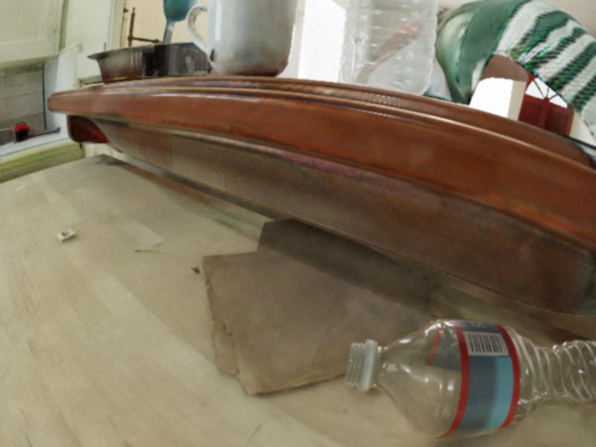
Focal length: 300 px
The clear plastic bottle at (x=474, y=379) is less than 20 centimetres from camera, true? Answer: yes
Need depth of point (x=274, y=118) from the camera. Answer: The distance between the lens and point (x=274, y=118) is 15.4 centimetres.
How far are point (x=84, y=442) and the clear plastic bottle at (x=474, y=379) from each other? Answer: In the real scene, point (x=84, y=442) and the clear plastic bottle at (x=474, y=379) are separated by 19.6 centimetres, point to point.
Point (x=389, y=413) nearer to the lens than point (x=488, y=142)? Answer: no
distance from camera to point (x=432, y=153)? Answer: The camera is separated from point (x=432, y=153) by 11.6 centimetres.
